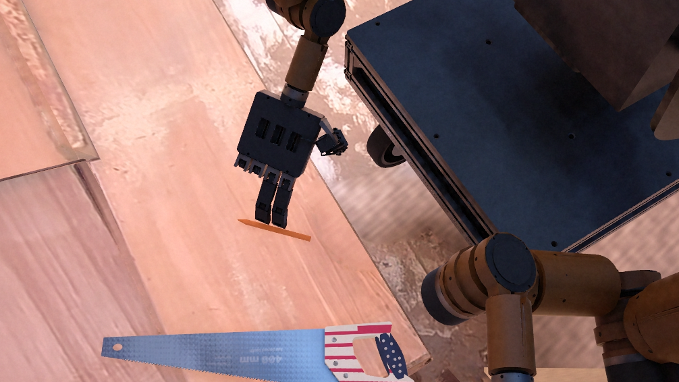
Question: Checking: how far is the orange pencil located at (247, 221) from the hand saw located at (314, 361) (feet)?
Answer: 1.0 ft

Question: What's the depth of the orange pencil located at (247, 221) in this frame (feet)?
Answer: 4.4 ft

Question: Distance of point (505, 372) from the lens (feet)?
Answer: 2.4 ft

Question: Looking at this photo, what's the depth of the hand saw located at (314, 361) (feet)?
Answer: 4.0 ft

